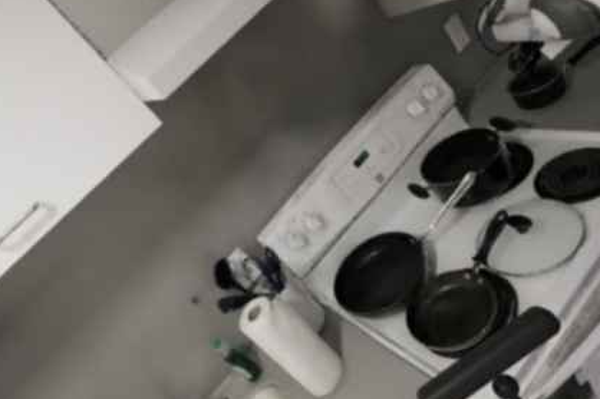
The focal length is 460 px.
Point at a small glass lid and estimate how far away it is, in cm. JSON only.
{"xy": [537, 76], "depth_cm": 133.9}
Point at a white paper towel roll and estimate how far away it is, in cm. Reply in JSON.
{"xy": [320, 378], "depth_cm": 108.5}
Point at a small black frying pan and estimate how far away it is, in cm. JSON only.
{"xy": [448, 316], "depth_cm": 104.6}
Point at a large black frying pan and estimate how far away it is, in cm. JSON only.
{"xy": [391, 287], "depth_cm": 121.7}
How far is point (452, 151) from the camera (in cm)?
138.0
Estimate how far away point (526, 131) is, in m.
1.329
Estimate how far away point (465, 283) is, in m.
1.073
